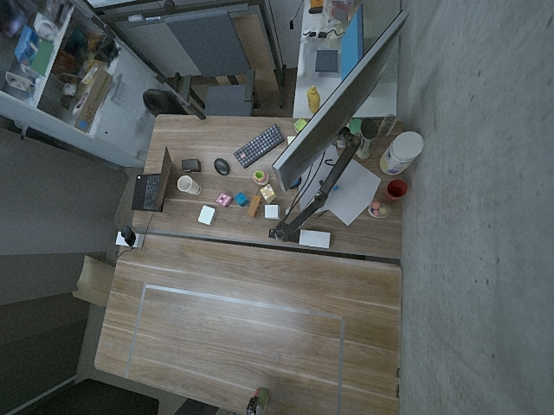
please estimate depth for the yellow bottle near (311, 94)
about 116.5 centimetres
What is the depth value of the white tub near (394, 164)?
about 92.2 centimetres
Is the keyboard near (258, 143) more than 60 centimetres from where the picture was taken? Yes or no?
yes
I need to know which is nearer the camera, the jar near (367, 143) or the monitor near (340, 102).
the monitor
Pixel (288, 324) and the white paper cup near (188, 183): distance?
about 89.9 centimetres
Need the camera-distance difference: the white paper cup near (188, 183) minus pixel (288, 324).
about 23.0 centimetres
depth of the black laptop near (146, 199)
about 128.5 centimetres
What distance separates pixel (413, 22) from the camera?
about 108.8 centimetres
